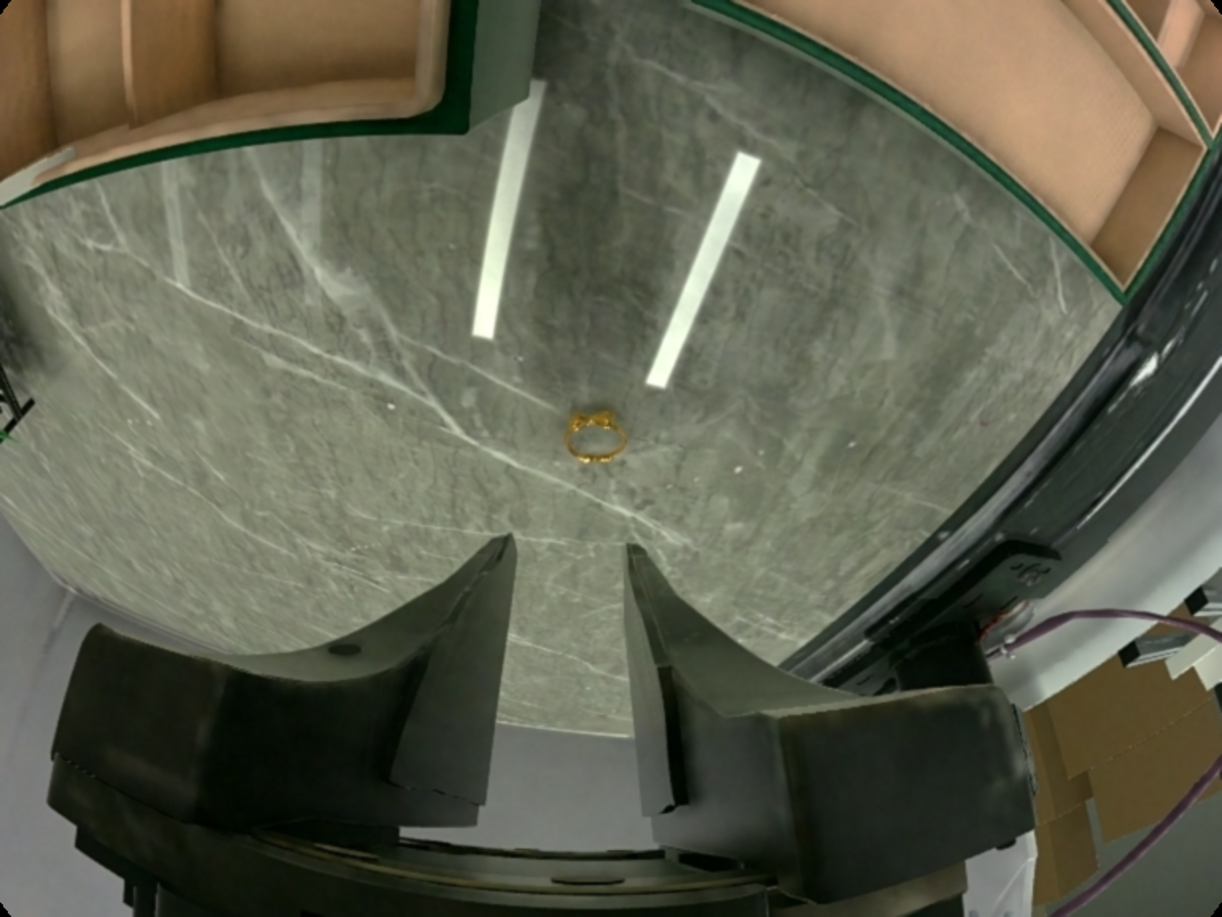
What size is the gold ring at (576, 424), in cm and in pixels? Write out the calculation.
Physical size ≈ 2.0 cm
Edges: (565, 437), (626, 437)
Apparent size = 626 - 565 = 61 px
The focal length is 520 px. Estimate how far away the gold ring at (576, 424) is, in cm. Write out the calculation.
Depth = focal length × physical size / apparent size = 520 × 2.0 / 61 = 17.0 cm
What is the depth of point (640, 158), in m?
0.113
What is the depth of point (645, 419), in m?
0.172
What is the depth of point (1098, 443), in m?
0.169
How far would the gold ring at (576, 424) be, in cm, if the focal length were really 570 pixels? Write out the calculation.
Depth = focal length × physical size / apparent size = 570 × 2.0 / 61 = 18.7 cm
